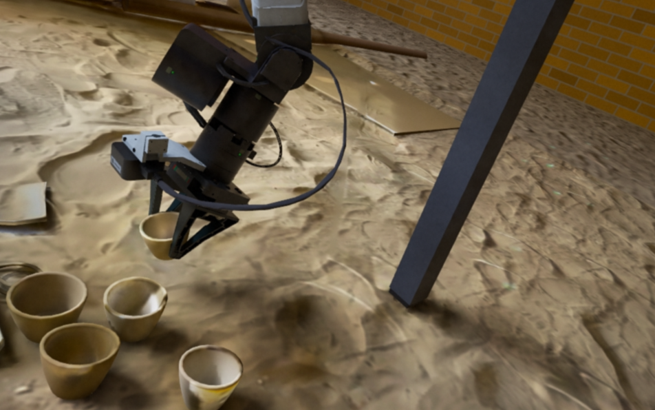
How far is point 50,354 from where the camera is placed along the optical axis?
16.01 inches

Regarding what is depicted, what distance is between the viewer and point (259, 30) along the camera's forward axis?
0.451 meters

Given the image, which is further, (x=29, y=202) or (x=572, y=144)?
(x=572, y=144)

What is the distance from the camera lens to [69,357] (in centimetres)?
42.5

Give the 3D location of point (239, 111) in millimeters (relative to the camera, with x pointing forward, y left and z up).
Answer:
(494, 94, 99)

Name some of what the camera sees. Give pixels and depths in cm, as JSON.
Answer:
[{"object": "clay cup", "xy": [66, 293], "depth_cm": 47.3}]

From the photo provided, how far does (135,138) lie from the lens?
18.72 inches

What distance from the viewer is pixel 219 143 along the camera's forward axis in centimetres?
49.8

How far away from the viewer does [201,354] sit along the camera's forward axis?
448mm

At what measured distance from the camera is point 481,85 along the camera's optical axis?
0.538 metres

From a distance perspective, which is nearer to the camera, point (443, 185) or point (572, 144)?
point (443, 185)

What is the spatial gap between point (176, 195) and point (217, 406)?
0.640ft

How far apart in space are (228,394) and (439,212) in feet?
1.106

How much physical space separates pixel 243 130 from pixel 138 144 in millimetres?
107

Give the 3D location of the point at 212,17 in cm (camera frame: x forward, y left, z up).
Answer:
(197.8, 48.6, 79.5)

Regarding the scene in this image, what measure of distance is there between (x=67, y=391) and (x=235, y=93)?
316 mm

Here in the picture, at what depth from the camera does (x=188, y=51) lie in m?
0.467

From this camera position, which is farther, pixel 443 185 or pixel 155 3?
pixel 155 3
